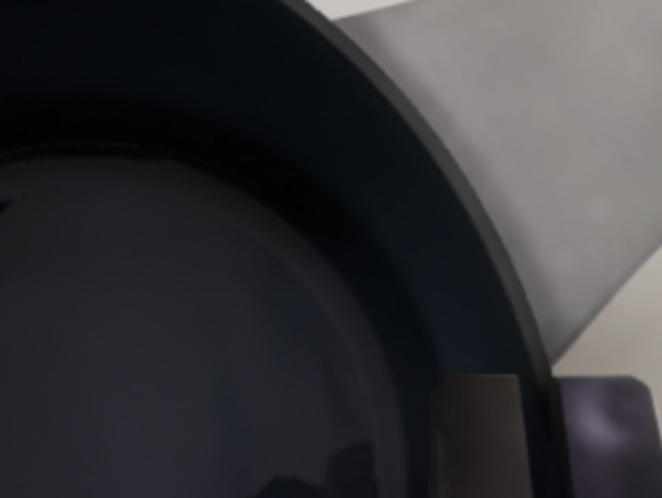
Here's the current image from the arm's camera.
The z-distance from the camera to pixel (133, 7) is 120 mm.
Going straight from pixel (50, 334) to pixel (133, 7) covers 66 mm.
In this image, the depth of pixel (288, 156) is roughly 161 mm.
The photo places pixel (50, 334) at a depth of 171 mm.
